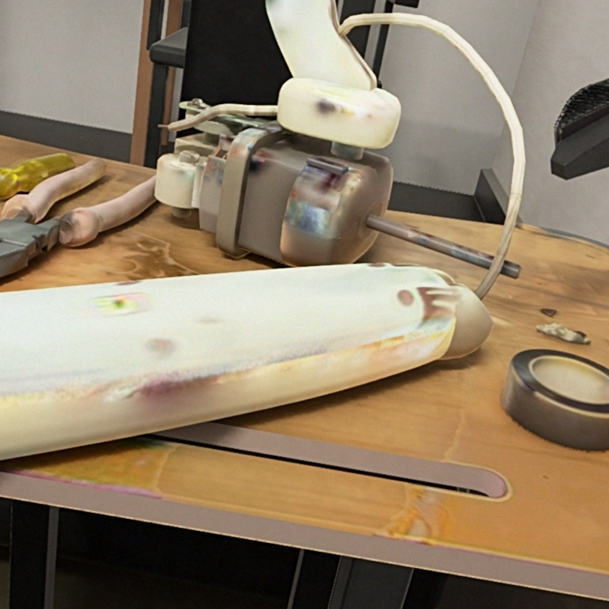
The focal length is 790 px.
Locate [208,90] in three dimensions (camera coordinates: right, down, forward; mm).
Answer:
(-101, -224, 818)

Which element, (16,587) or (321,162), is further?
(16,587)

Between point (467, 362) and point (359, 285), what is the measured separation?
0.087m

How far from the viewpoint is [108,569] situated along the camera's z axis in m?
0.894

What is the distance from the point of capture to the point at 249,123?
458 millimetres

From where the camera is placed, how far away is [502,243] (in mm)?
392

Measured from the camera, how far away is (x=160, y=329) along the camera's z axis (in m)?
0.274

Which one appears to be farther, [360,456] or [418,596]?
[418,596]

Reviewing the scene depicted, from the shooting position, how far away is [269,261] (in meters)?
0.462

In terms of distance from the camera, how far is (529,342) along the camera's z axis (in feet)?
1.383

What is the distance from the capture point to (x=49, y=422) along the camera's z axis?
24.7cm

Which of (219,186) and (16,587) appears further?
(16,587)

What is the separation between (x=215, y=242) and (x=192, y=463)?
0.217m

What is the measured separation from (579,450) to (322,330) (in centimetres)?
12.3

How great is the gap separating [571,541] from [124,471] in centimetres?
15.7

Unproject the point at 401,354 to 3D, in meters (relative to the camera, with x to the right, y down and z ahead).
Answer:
(0.041, 0.021, 0.331)

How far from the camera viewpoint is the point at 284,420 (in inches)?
12.31
